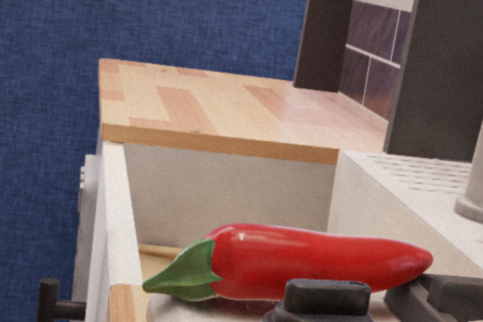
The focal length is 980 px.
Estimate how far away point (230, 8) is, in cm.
105.8
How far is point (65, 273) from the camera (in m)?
1.107
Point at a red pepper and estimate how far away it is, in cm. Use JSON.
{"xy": [243, 269], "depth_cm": 28.6}
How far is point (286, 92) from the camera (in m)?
0.950
